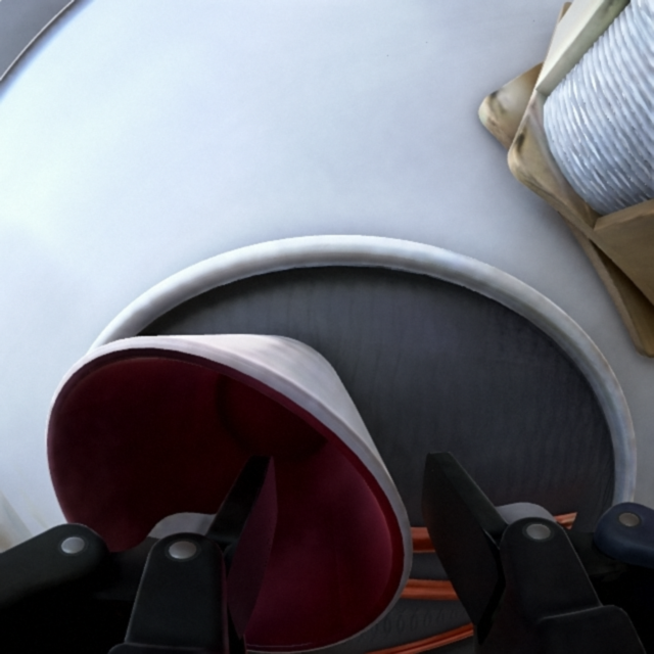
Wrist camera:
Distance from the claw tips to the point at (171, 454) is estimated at 0.07 meters.
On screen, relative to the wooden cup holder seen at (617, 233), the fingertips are lower.
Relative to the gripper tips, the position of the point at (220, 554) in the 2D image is lower.
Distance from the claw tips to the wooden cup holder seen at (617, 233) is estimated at 0.17 meters.
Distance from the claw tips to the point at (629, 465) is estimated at 0.20 meters.
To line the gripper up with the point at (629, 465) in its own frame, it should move 0.19 meters right and 0.05 meters down.
